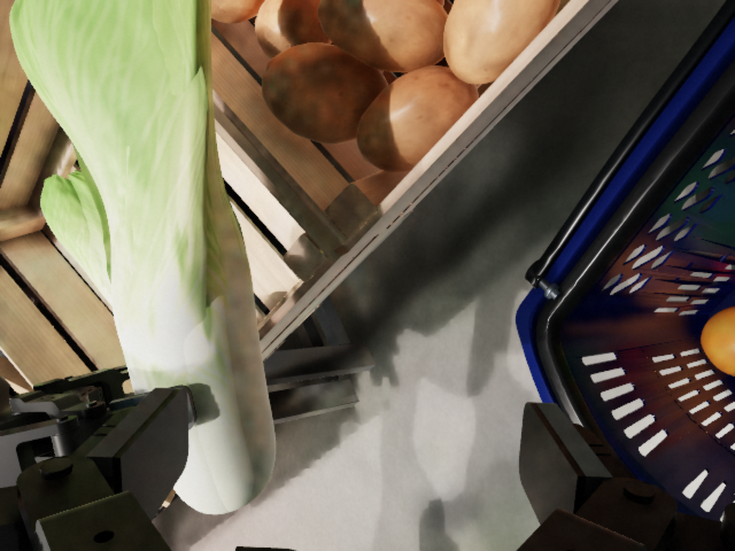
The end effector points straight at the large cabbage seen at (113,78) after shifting 12.3 cm left and 10.9 cm up.
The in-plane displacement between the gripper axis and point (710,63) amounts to 22.3 cm right and 13.3 cm up.
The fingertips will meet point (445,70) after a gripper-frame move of 4.9 cm right, 12.8 cm up and 23.6 cm forward.
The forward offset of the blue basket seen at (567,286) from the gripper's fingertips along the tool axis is 28.3 cm.
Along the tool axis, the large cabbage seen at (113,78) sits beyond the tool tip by 14.4 cm.
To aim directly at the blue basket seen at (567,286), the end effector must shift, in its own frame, down.
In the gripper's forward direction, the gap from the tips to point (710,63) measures 24.7 cm.
